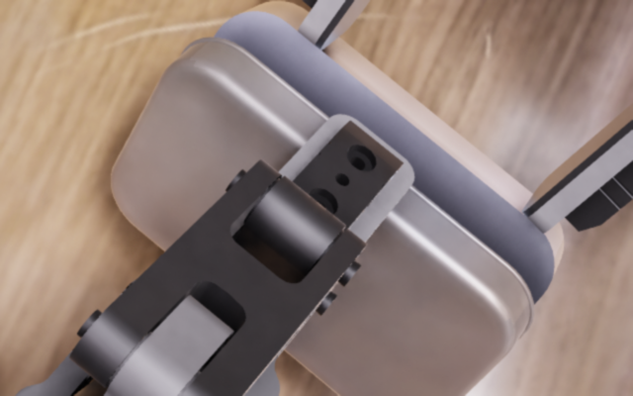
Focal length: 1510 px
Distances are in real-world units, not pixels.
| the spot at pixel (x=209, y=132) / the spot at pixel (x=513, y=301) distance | 7.5 cm |
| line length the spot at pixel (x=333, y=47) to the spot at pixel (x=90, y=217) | 8.4 cm |
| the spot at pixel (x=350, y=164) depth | 29.8 cm |
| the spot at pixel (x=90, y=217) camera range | 38.5 cm |
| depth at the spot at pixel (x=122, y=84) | 39.3 cm |
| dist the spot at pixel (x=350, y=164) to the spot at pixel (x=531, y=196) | 6.1 cm |
